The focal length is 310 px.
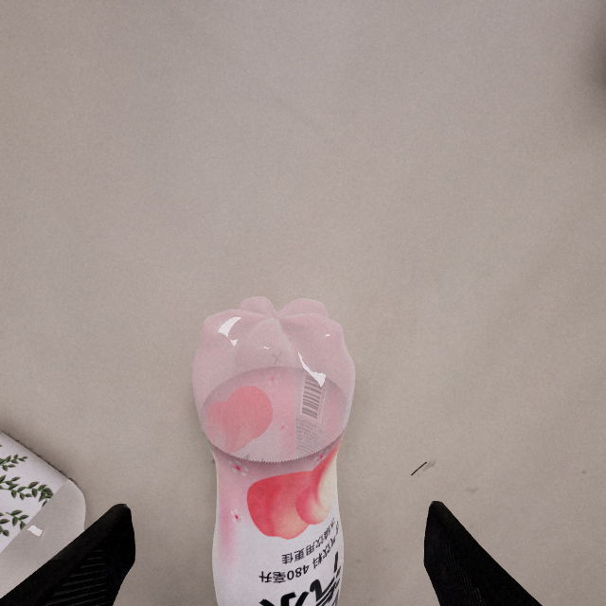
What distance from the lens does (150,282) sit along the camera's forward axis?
156 millimetres

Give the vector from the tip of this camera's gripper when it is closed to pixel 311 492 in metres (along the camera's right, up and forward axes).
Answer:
(0.012, 0.006, 0.013)

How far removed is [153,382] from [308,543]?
11.4cm

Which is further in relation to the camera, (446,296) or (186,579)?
(186,579)

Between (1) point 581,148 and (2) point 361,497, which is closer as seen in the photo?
(1) point 581,148

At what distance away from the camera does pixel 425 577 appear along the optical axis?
0.208m

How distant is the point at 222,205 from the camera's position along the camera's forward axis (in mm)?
141

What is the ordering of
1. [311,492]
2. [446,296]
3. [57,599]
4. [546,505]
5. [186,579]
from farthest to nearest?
[186,579], [546,505], [446,296], [311,492], [57,599]

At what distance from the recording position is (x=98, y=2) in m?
0.120

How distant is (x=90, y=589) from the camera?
86 mm

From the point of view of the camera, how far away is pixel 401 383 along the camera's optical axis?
16.2 centimetres

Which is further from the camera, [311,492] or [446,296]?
[446,296]

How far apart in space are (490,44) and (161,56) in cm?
12.7

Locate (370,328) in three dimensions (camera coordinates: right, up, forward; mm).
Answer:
(34, -13, 154)

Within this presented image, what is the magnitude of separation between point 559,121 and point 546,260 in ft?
0.181

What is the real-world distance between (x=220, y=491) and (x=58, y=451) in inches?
5.63

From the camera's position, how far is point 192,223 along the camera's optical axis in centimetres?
14.5

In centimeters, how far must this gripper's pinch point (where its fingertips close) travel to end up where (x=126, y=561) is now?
5.1

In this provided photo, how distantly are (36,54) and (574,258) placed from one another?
0.245m

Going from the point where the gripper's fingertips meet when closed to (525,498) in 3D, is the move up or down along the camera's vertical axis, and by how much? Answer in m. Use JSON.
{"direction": "down", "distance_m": 0.034}

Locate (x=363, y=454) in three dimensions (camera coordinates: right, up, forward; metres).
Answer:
(0.035, -0.089, 0.179)

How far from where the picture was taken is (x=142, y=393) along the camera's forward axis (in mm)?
179

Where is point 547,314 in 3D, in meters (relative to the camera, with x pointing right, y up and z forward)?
(0.115, -0.006, 0.144)

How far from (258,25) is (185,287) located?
114mm

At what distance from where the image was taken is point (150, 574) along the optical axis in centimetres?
23.2

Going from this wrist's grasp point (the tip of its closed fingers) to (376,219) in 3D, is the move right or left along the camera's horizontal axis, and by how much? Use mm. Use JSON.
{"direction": "right", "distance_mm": 41}

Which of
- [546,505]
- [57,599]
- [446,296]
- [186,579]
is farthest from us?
[186,579]
